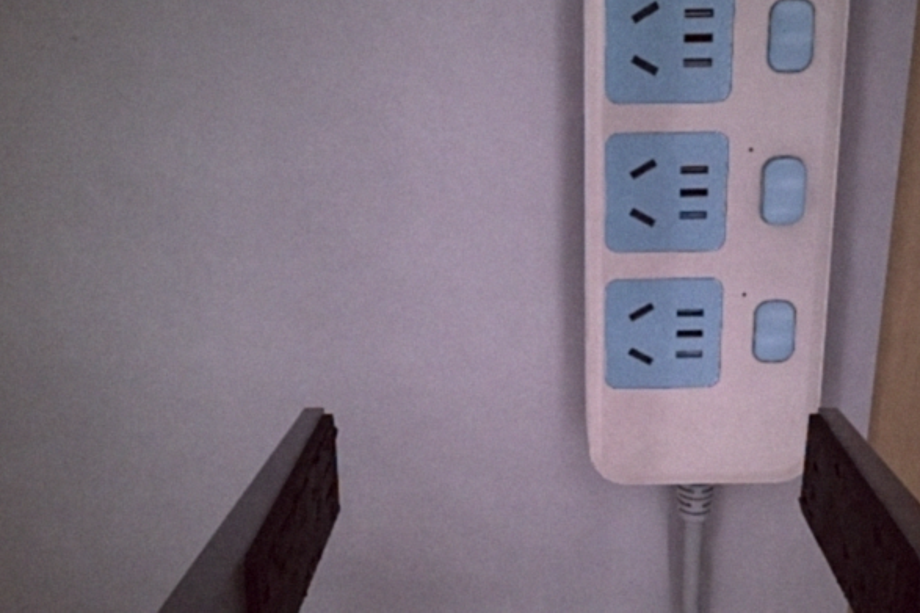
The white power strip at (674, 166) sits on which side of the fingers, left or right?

Right.

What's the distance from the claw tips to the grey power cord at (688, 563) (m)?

0.134 meters.

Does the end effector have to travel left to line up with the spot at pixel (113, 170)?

Yes.

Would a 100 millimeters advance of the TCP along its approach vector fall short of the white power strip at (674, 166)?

No.

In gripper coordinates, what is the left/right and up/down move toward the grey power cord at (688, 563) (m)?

Right: 0.042 meters, then down: 0.086 meters.

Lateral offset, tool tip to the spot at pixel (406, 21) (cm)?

Left: 4.6 centimeters.

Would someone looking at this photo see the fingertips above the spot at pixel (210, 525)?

Yes.

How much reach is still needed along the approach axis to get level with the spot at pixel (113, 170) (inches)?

4.3 inches.

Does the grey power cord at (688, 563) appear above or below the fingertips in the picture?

Below.

